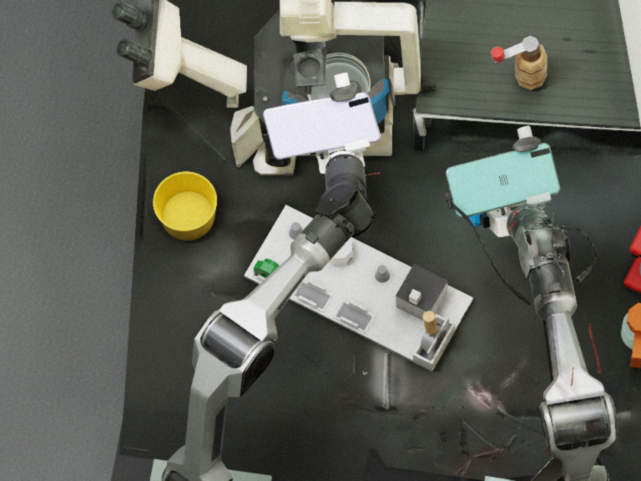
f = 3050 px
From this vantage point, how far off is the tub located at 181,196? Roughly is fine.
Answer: 4.7 m.
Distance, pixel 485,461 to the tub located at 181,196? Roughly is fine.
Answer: 0.6 m.
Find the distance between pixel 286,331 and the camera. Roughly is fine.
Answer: 4.6 m.
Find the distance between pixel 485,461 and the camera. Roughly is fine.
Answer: 4.5 m.
